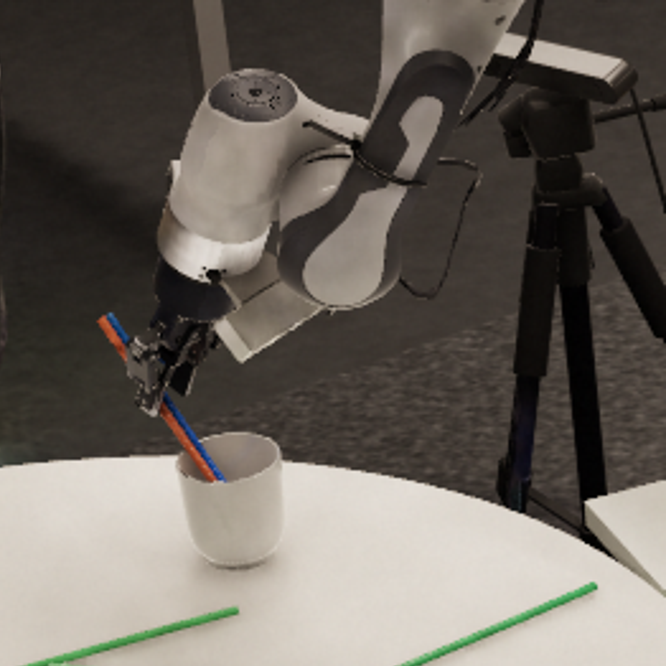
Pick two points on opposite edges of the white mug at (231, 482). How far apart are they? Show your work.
Actual size ≈ 12.1 cm
Edge pixels: (224, 435), (246, 569)
Size in the image = √((246 - 224)² + (569 - 435)²) = 136 px
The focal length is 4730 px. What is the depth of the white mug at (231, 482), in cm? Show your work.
Depth = focal length × actual size / size in the image = 4730 × 12.1 / 136 = 420.8 cm
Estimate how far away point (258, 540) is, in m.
4.07
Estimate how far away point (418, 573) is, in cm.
405.0
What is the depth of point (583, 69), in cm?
414.5
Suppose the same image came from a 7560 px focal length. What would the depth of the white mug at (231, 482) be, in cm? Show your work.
Depth = focal length × actual size / size in the image = 7560 × 12.1 / 136 = 672.6 cm
